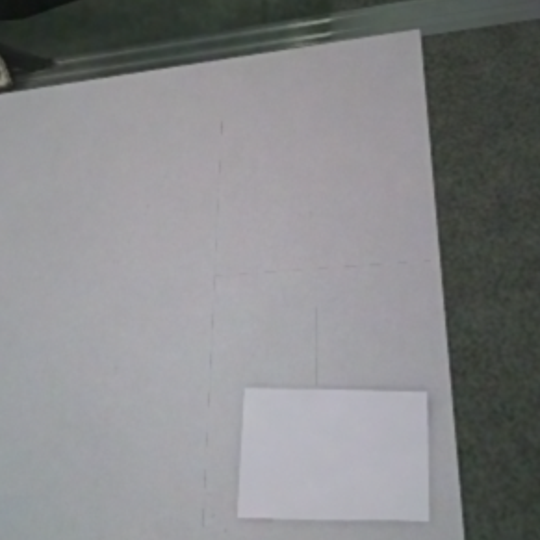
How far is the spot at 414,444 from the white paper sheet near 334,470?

About 6.4 cm.

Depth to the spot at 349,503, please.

47.9 cm from the camera.

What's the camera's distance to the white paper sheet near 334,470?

The depth is 49.2 cm.

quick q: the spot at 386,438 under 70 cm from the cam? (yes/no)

yes

